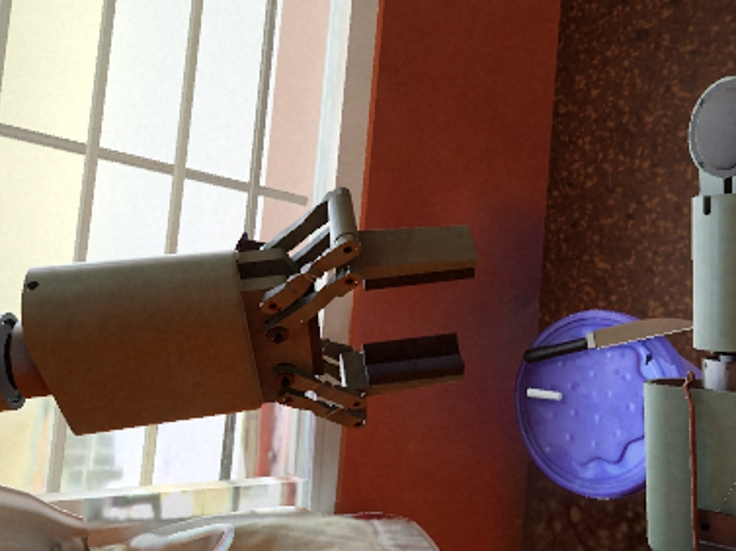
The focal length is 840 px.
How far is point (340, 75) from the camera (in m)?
1.038
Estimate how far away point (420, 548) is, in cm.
97.0
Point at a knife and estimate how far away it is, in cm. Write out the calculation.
Position in the image: (641, 329)
Edge pixels: (523, 354), (684, 320)
Span in the image = sqrt((684 - 523)^2 + (354 - 320)^2) = 165 px
Real span ≈ 20.9 cm
Depth = focal length * real span / span in the image = 840 * 20.9 / 165 = 106.4 cm
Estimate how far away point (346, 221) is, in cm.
34.5
